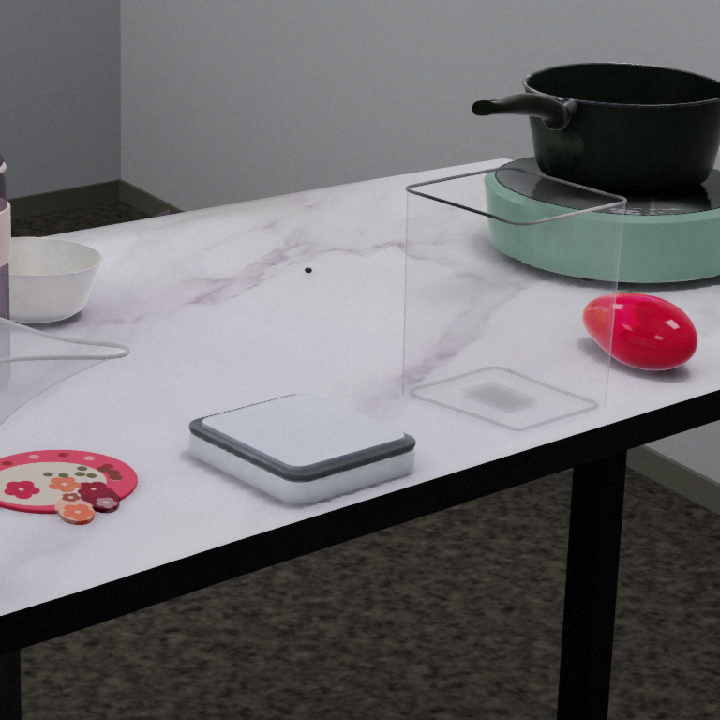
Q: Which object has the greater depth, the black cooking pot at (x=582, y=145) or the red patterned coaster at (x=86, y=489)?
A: the black cooking pot
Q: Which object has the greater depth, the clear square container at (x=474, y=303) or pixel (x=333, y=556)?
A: pixel (x=333, y=556)
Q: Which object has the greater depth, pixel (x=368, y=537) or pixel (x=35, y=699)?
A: pixel (x=368, y=537)
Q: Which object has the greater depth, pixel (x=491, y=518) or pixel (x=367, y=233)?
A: pixel (x=491, y=518)
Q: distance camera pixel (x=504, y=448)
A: 171 cm
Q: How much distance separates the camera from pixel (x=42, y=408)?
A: 176 cm
